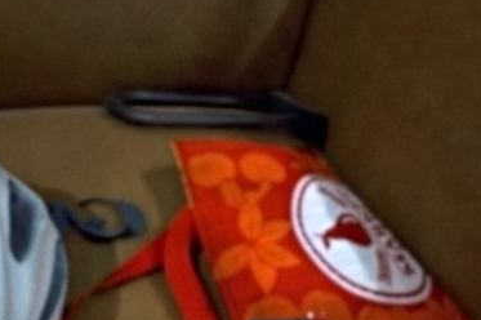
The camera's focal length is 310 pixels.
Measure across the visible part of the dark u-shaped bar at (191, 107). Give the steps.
True size ~ 28.1 cm
Opposite edges: (106, 99), (328, 120)
Apparent size = sqrt((328 - 106)**2 + (120 - 99)**2) = 223 px
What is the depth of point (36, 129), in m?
0.34
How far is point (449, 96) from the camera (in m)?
0.29
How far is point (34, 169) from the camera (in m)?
0.31
